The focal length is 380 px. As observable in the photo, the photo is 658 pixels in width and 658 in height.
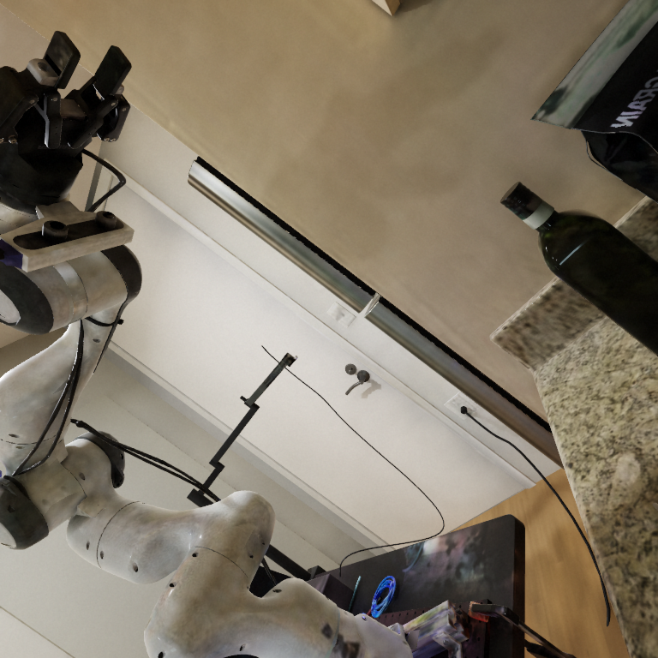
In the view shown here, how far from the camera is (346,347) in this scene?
180.0 centimetres

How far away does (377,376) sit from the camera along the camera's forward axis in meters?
1.833

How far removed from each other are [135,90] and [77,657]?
1881mm

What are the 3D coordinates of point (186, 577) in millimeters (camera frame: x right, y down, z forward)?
(-201, 351, 535)

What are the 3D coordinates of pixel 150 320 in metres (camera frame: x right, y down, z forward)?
(-0.984, -0.050, 2.092)

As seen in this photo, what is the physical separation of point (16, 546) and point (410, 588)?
29.07 inches

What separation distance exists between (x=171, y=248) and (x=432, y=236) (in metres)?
1.509

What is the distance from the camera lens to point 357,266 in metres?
0.774

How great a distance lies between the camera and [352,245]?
0.758 m

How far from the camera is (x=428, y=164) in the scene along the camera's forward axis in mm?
658

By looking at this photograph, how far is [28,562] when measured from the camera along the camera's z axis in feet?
4.926

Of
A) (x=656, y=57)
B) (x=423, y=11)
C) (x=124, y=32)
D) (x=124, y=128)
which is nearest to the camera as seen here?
(x=656, y=57)

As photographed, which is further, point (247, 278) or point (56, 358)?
point (247, 278)

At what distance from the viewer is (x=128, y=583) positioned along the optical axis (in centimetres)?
162.4

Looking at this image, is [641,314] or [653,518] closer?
[653,518]

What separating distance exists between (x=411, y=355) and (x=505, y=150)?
119.7cm

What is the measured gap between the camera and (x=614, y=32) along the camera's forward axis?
0.444 metres

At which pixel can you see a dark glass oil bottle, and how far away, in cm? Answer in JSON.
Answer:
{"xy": [613, 291], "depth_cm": 44.4}
